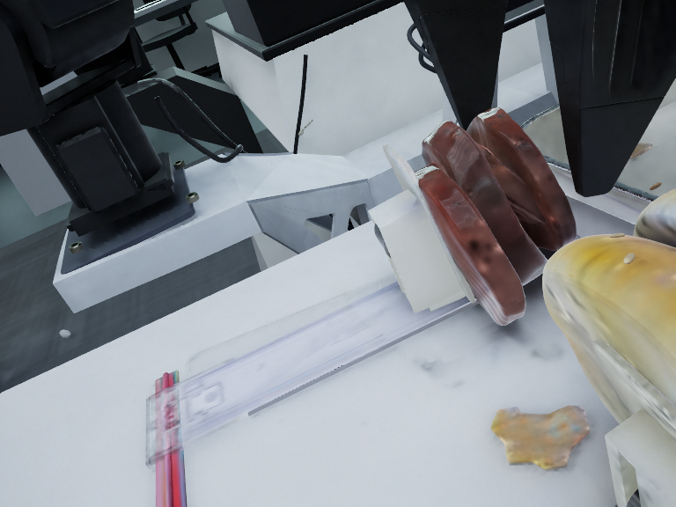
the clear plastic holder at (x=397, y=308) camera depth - 0.25m.
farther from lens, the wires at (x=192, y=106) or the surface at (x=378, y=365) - The wires at (x=192, y=106).
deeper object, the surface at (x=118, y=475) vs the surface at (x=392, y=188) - The surface at (x=392, y=188).
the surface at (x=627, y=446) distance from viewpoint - 0.12m.
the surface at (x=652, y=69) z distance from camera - 0.17m.
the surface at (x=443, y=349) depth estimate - 0.22m.
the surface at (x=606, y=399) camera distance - 0.16m.
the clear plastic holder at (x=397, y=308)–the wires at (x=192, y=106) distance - 0.33m.
